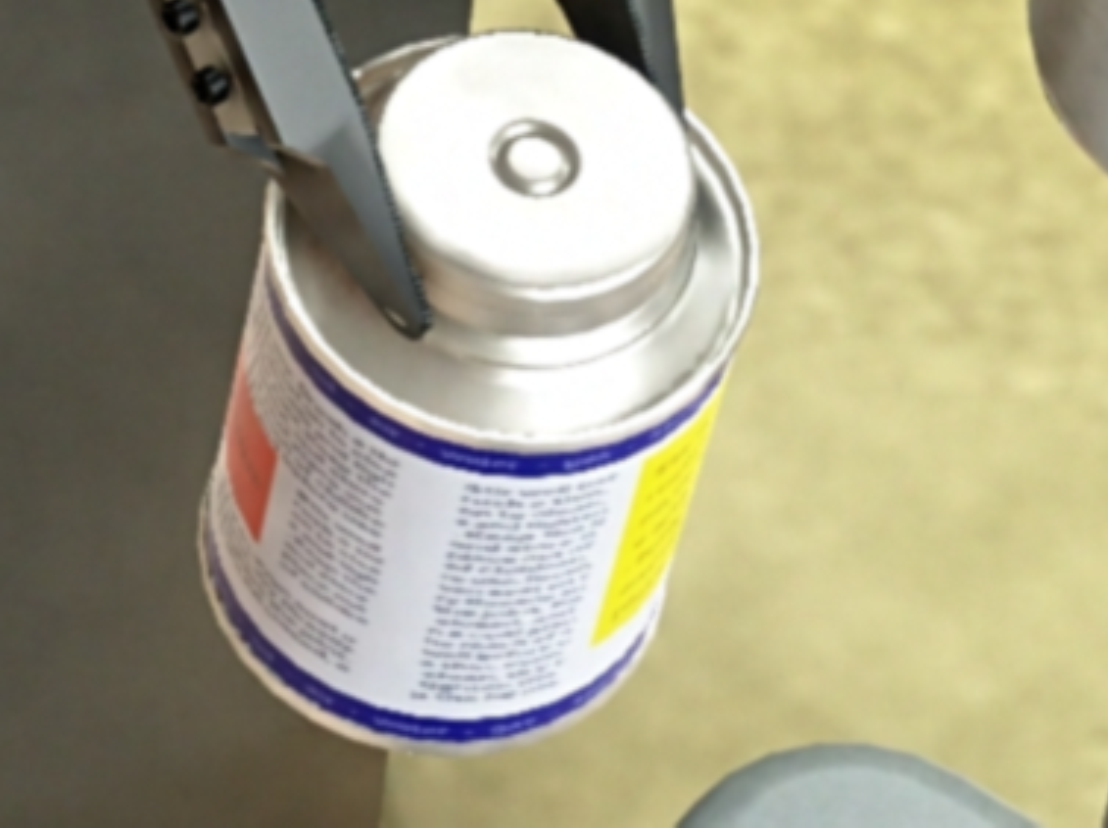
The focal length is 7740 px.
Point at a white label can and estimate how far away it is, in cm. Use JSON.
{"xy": [492, 594], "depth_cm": 104.8}
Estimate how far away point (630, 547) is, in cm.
105.3
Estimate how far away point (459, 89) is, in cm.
102.6
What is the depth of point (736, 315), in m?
1.035
